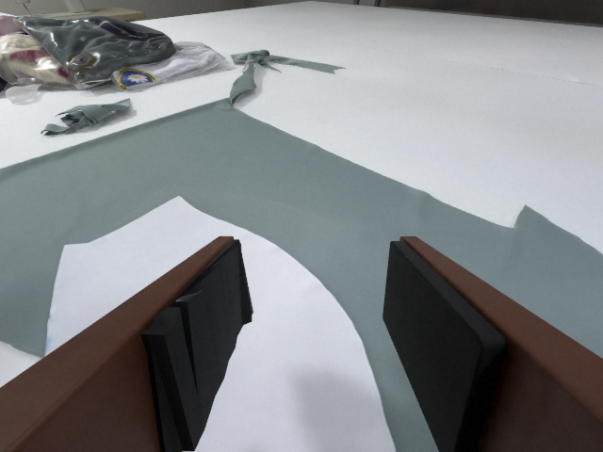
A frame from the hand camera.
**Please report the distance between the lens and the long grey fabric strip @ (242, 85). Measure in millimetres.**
Approximately 459 millimetres

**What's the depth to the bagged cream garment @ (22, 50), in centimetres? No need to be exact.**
Approximately 45 centimetres

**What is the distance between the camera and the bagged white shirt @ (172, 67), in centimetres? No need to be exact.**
Approximately 51 centimetres

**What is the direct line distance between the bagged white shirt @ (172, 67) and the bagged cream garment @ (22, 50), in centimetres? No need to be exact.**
Approximately 27 centimetres

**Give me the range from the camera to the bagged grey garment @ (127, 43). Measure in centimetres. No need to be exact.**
Approximately 49 centimetres

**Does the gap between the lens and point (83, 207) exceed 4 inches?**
Yes

